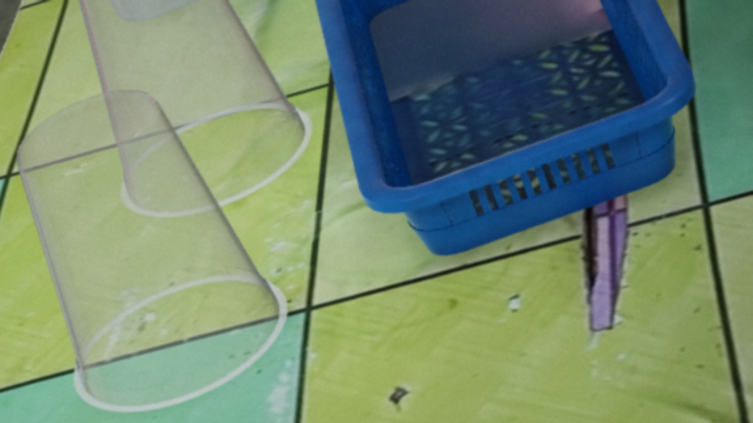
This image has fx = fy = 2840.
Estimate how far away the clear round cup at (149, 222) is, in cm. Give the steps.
True span ~ 14.5 cm
Edge pixels: (115, 91), (194, 397)
Apparent span = sqrt((194 - 115)**2 + (397 - 91)**2) = 316 px
Depth = focal length * true span / apparent span = 2840 * 14.5 / 316 = 130.3 cm
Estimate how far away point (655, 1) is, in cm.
136.7
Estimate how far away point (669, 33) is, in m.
1.334
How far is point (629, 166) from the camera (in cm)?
130.7
